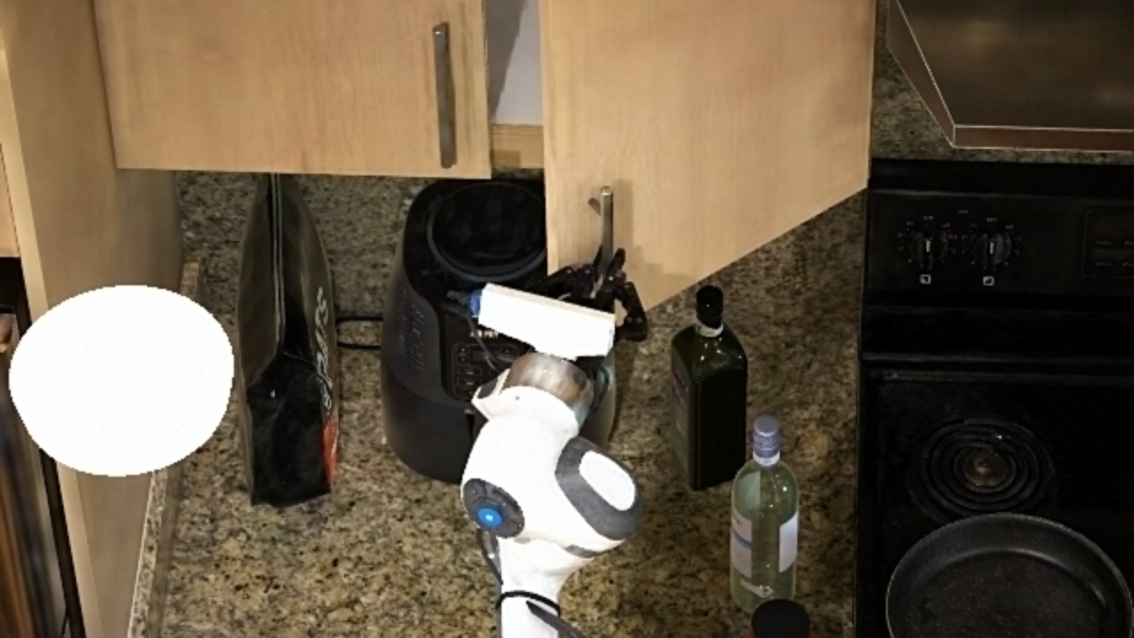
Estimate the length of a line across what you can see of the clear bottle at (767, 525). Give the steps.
Real size ~ 7.3 cm
Opposite edges: (731, 524), (796, 526)
Apparent size = sqrt((796 - 731)**2 + (526 - 524)**2) = 65 px
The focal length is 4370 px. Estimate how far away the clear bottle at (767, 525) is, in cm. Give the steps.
Depth = focal length * real size / apparent size = 4370 * 7.3 / 65 = 490.8 cm
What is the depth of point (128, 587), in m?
4.907
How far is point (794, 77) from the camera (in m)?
4.458
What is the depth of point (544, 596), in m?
4.307
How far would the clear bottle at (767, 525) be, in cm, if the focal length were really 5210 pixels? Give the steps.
Depth = focal length * real size / apparent size = 5210 * 7.3 / 65 = 585.1 cm
